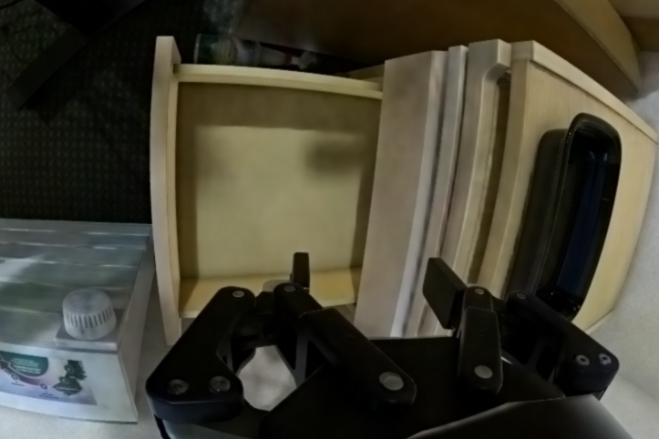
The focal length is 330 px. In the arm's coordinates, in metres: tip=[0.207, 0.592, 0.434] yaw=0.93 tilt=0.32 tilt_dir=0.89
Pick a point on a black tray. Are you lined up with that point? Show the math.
Black tray: pixel (564, 220)
Going straight down, the gripper lands at: (255, 164)
Offset right in the image ≈ 0.257 m
Offset up in the image ≈ 0.006 m (as if seen from straight overhead; perspective puts the point's pixel below the landing spot)
Image right, in the arm's axes = (cos(yaw), sin(yaw)) = (cos(0.93), sin(0.93)) = (0.598, 0.802)
Image up, in the arm's axes = (-sin(yaw), cos(yaw)) = (-0.802, 0.598)
Move = offset right * image right + offset up * image up = 0.257 * (0.598, 0.802) + 0.006 * (-0.802, 0.598) = (0.149, 0.210) m
Goal = tip + move = (0.207, 0.592) + (0.149, 0.210) = (0.356, 0.802) m
Distance to move = sqrt(0.149^2 + 0.210^2) = 0.257 m
Lined up (within 0.02 m)? 0.257 >= 0.02, so no
